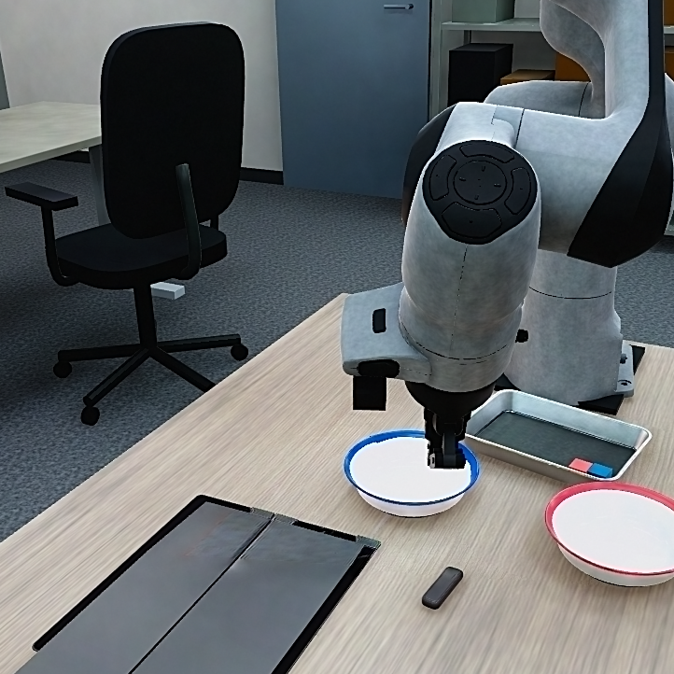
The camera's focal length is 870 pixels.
| measured depth of the white dish seen at (656, 533) | 0.858 m |
| depth order the point at (168, 238) vs the grey tray seen at (529, 462) - farther | The point at (168, 238) |
| Euclidean the grey tray seen at (529, 462)–the white dish seen at (656, 533) | 0.156 m |
| the point at (596, 59) camera depth | 0.930 m |
| the point at (454, 584) compared to the point at (179, 276), nearer | The point at (454, 584) |
| estimated depth of the point at (601, 456) | 0.997 m |
| depth at the point at (575, 328) | 1.077 m |
